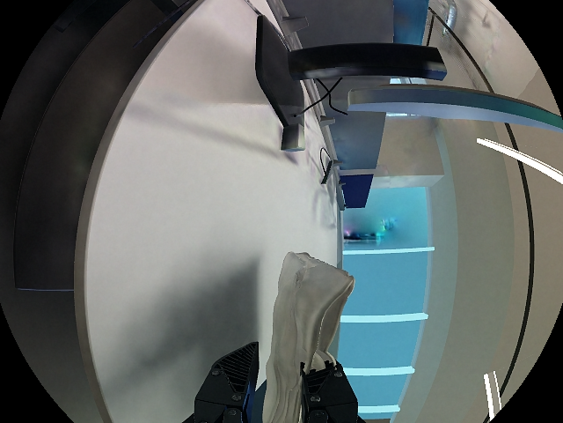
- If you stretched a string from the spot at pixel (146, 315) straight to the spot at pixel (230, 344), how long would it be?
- 11.4 cm
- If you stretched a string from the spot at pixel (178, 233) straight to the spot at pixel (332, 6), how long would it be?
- 65.0 cm
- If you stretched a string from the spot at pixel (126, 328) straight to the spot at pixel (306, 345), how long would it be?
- 10.8 cm
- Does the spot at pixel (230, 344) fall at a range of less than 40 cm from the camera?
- Yes
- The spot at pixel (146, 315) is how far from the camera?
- 9.9 cm
